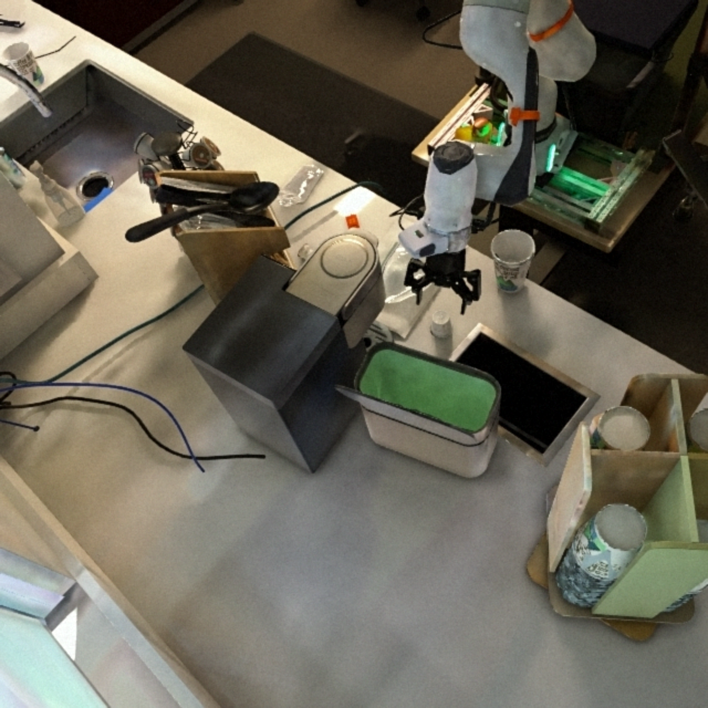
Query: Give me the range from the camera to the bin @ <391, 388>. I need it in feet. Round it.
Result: 4
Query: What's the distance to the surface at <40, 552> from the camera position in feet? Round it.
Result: 4
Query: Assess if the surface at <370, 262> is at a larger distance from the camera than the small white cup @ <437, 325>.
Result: no
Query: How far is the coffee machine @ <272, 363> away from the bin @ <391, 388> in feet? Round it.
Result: 1
